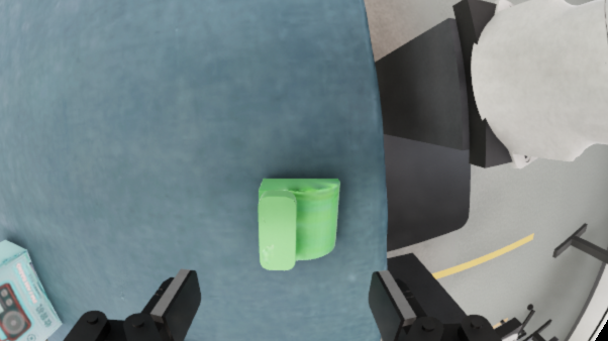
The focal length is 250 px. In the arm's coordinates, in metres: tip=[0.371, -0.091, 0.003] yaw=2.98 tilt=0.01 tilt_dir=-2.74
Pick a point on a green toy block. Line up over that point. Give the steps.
Green toy block: pixel (307, 213)
Going straight down, the gripper lands at: (285, 232)
Error right in the image ≈ 0.017 m
Error up in the image ≈ 0.009 m
Image right, in the arm's axes = (cos(yaw), sin(yaw)) = (cos(2.98), sin(2.98)) = (-0.987, 0.161)
Image up, in the arm's axes = (-sin(yaw), cos(yaw)) = (-0.161, -0.987)
Move = error right × image right + error up × image up = 0.017 × (-0.987, 0.161) + 0.009 × (-0.161, -0.987) = (-0.018, -0.006) m
Target = tip + move = (0.371, -0.091) + (-0.018, -0.006) = (0.353, -0.097) m
Length of the move = √((-0.018)² + (-0.006)²) = 0.019 m
Lined up before moving (within 0.02 m)? 0.019 < 0.02, so yes
